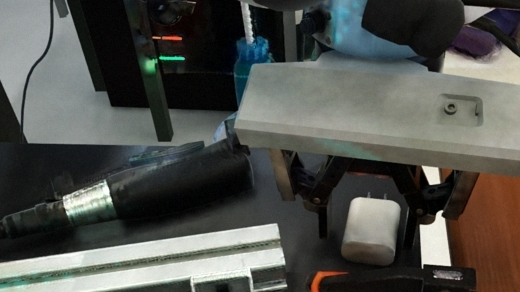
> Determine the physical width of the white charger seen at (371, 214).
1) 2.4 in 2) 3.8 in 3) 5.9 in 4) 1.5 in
4
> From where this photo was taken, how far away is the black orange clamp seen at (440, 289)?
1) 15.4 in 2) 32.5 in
1
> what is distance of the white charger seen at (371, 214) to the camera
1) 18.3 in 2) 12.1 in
1
